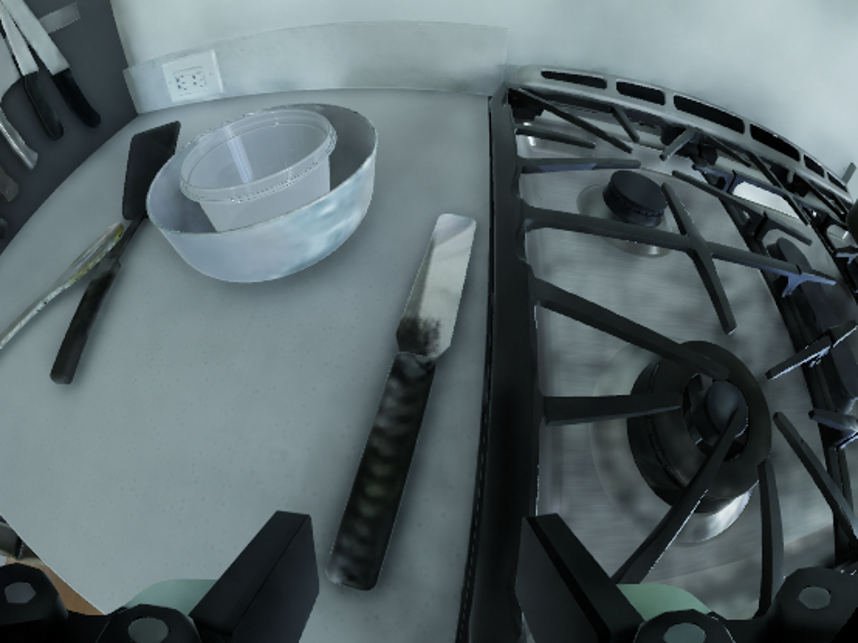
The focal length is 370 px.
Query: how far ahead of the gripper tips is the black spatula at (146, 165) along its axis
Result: 21.3 centimetres
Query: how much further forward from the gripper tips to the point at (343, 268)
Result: 18.3 centimetres
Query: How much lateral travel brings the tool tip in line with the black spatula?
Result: 29.1 centimetres to the left
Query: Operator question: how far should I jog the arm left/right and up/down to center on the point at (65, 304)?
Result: 33.2 centimetres to the left / 6.4 centimetres up
